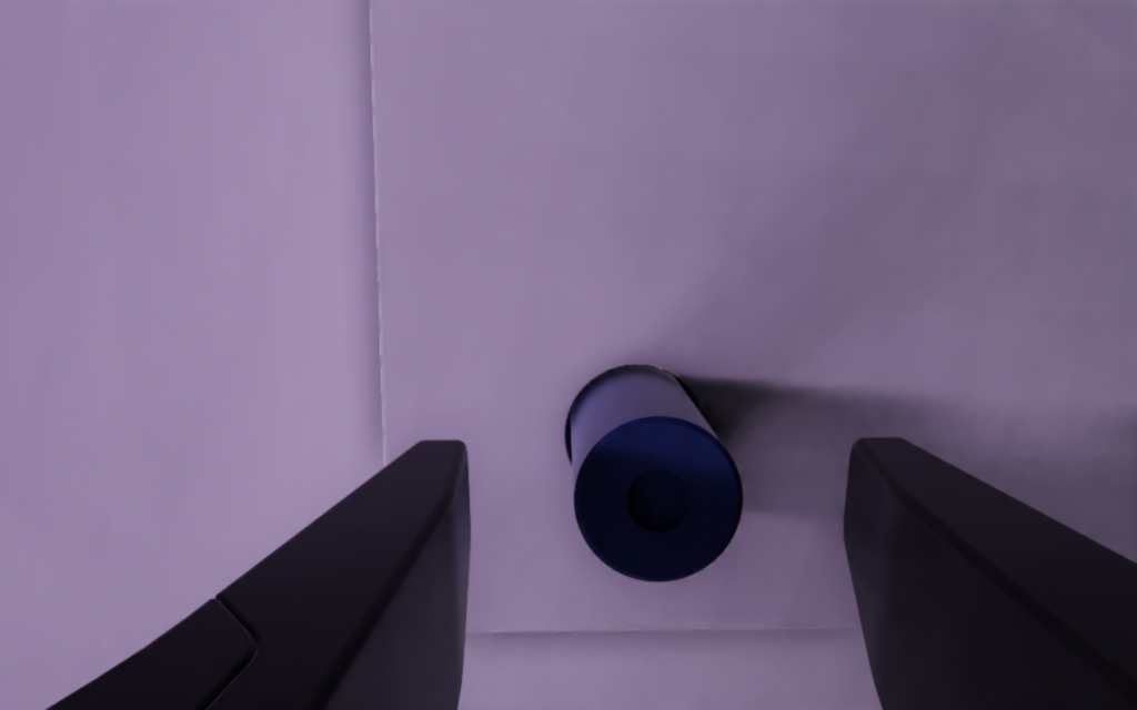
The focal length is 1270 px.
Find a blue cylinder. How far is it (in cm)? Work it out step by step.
Position in the image: (632, 479)
Edge pixels: (577, 524), (711, 429)
Size in the image = √((711 − 577)² + (524 − 429)²) = 164 px
Real size ≈ 1.5 cm
Distance from the camera = focal length × real size / size in the image = 1270 × 1.5 / 164 = 11.6 cm
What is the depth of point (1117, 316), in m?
0.150
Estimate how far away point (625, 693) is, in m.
0.169
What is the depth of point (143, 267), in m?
0.163
